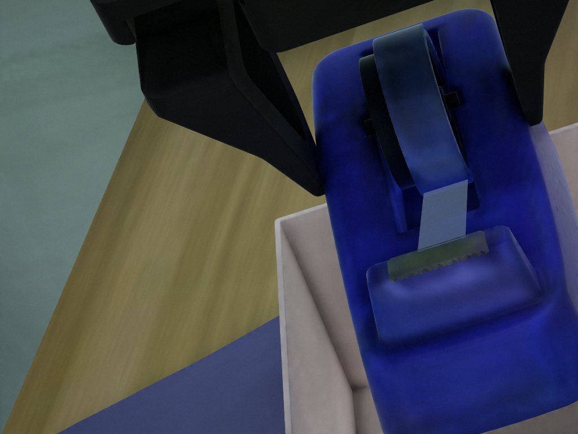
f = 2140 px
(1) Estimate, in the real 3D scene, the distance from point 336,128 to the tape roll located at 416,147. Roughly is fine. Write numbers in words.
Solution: Three centimetres
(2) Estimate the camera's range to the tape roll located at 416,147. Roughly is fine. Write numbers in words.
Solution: Fifty-one centimetres
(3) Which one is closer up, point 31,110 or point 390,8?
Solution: Point 390,8
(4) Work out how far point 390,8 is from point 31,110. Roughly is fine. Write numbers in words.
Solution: Fifty-six centimetres
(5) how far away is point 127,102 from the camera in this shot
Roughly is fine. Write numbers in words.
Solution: Ninety-nine centimetres
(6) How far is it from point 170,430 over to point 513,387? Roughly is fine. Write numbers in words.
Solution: Twenty-one centimetres
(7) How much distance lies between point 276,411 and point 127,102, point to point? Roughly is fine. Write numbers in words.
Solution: Thirty-five centimetres
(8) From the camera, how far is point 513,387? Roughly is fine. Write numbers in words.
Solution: Forty-nine centimetres
